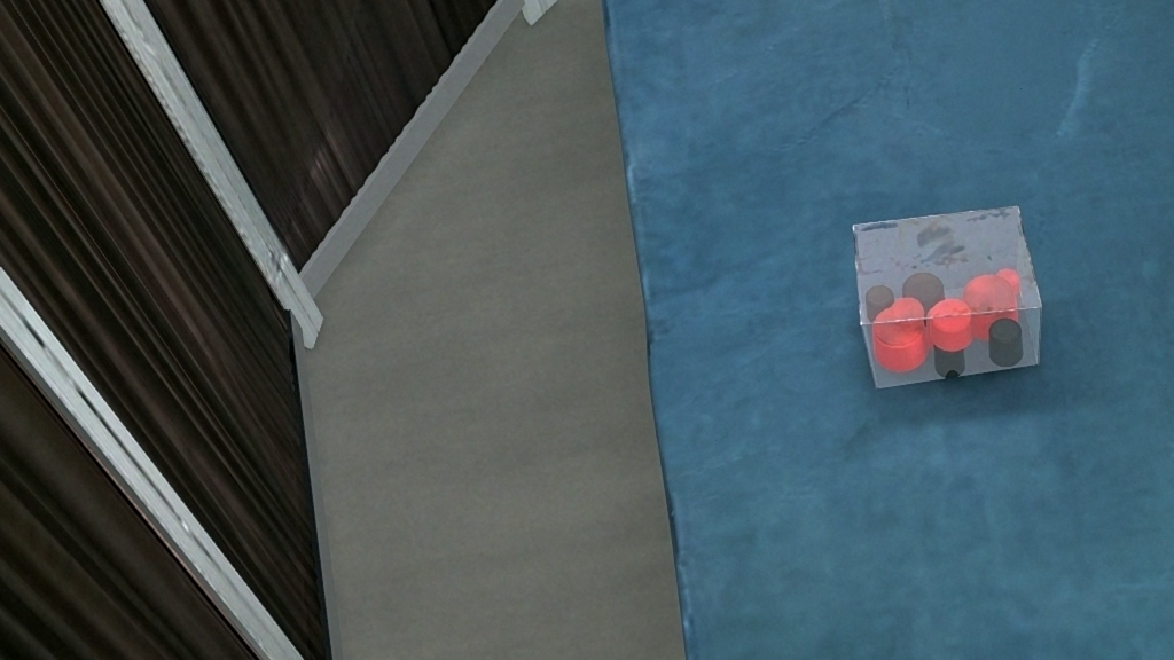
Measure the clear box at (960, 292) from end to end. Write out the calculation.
Actual span: about 10.9 cm
Edge pixels: (858, 307), (1036, 281)
Apparent span = sqrt((1036 - 858)^2 + (307 - 281)^2) = 180 px
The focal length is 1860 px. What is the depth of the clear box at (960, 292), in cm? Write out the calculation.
Depth = focal length * actual span / apparent span = 1860 * 10.9 / 180 = 112.6 cm
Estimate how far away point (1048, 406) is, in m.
1.19
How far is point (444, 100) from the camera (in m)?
2.38
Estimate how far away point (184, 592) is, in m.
1.52
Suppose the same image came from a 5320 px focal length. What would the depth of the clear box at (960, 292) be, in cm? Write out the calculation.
Depth = focal length * actual span / apparent span = 5320 * 10.9 / 180 = 322.2 cm
